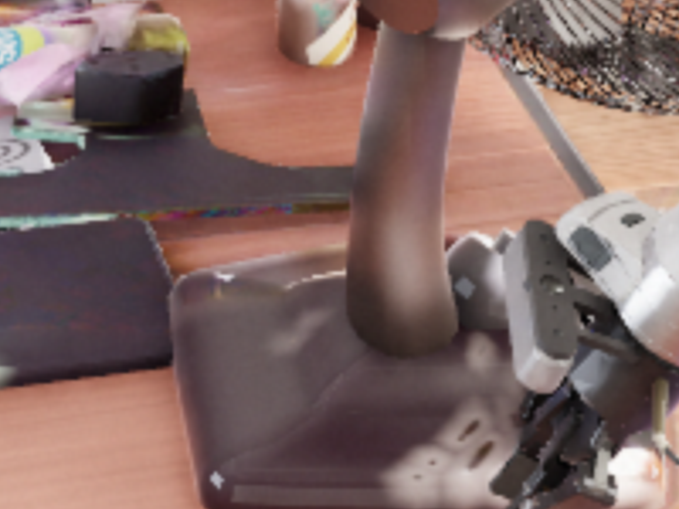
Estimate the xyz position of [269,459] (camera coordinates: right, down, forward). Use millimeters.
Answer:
(-47, 140, 2280)

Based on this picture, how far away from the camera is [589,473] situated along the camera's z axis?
202.3cm

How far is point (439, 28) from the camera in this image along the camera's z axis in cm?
213.3

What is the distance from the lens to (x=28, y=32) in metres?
2.644

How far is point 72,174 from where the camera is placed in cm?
257.4

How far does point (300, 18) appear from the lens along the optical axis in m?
2.746

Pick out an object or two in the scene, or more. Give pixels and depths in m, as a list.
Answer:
- black tablet case (49,317): 2.428 m
- black desk fan (398,385): 2.322 m

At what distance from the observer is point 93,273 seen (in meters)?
2.470

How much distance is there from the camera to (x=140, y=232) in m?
2.511

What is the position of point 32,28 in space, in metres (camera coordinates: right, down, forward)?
(-0.243, -0.179, 2.650)

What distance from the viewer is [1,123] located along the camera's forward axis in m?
2.642
